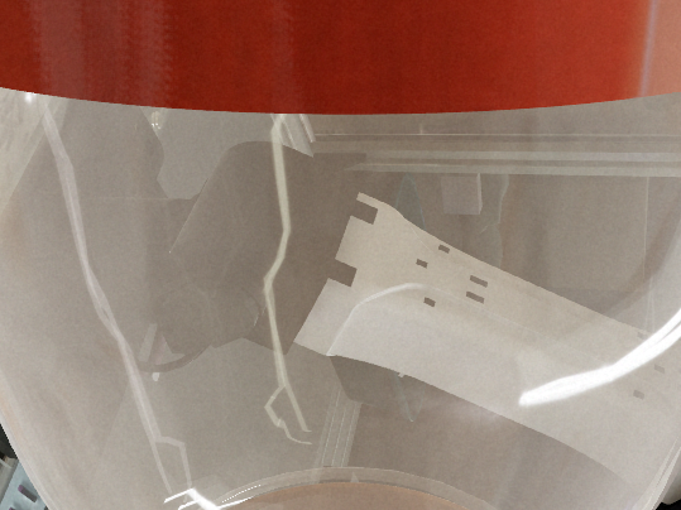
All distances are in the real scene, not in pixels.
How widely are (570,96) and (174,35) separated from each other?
0.051ft

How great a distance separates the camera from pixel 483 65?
35 mm

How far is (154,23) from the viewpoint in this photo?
1.38 inches

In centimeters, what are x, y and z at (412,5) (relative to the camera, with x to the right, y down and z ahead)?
(0.3, -0.9, 3.4)

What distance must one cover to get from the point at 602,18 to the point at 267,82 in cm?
1.3

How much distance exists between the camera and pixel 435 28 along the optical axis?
0.034 meters

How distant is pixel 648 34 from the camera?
3.7 cm

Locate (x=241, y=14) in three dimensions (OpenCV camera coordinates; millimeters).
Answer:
(-4, -9, 34)

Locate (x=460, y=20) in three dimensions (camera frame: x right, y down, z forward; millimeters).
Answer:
(4, -9, 34)

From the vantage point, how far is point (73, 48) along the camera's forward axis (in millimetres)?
37

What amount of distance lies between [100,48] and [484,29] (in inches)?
0.59

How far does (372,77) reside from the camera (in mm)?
35

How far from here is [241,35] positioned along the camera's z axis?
0.114ft

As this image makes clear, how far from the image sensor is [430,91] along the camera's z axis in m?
0.035

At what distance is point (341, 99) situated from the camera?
35 mm
